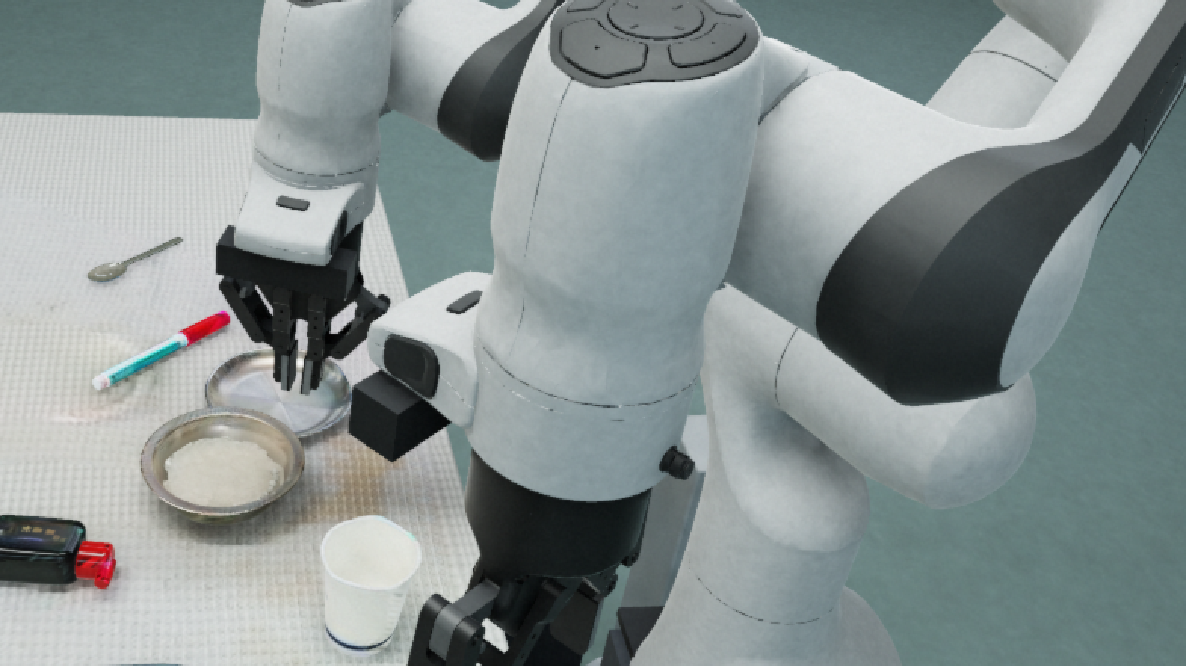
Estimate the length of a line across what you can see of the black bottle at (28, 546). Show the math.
Real size ≈ 5.1 cm
Edge pixels: (26, 582), (31, 516)
Apparent size = sqrt((31 - 26)^2 + (582 - 516)^2) = 66 px
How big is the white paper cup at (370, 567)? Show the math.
Real size ≈ 10.3 cm
Edge pixels: (370, 515), (370, 655)
Apparent size = 655 - 515 = 140 px
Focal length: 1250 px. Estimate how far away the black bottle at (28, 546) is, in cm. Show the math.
Distance from the camera = focal length * real size / apparent size = 1250 * 5.1 / 66 = 96.6 cm
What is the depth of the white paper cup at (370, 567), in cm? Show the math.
Distance from the camera = focal length * real size / apparent size = 1250 * 10.3 / 140 = 92.0 cm
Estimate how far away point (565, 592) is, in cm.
52.1
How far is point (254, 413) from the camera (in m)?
1.106
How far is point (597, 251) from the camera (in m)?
0.410
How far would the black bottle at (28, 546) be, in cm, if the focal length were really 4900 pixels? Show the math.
Distance from the camera = focal length * real size / apparent size = 4900 * 5.1 / 66 = 378.6 cm
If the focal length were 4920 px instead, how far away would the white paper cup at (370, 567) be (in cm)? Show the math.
Distance from the camera = focal length * real size / apparent size = 4920 * 10.3 / 140 = 362.0 cm
